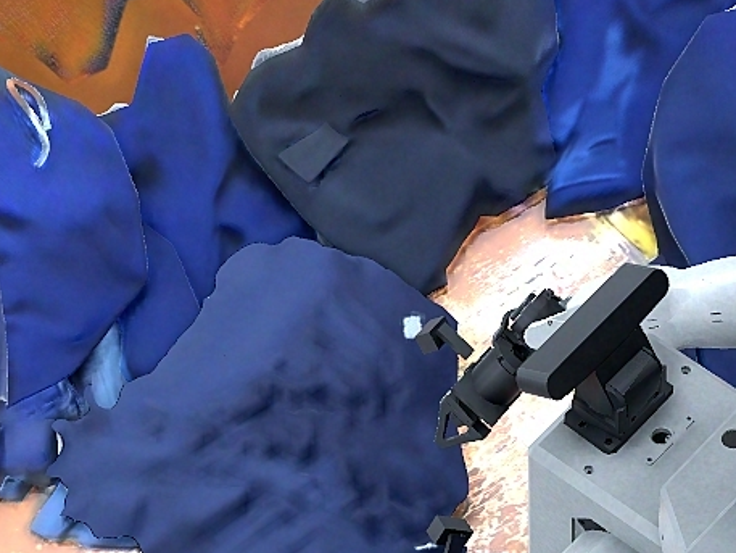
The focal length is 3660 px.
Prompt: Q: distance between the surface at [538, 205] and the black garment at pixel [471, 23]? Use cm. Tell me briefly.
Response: Somewhere around 25 cm.

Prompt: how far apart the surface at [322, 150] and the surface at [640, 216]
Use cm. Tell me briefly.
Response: ~41 cm

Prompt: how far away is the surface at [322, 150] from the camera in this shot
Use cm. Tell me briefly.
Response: Looks like 462 cm.

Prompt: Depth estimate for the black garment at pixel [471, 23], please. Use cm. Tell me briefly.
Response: It's 472 cm away.

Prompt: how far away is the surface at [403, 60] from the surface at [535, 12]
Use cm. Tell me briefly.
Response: Roughly 20 cm in a straight line.

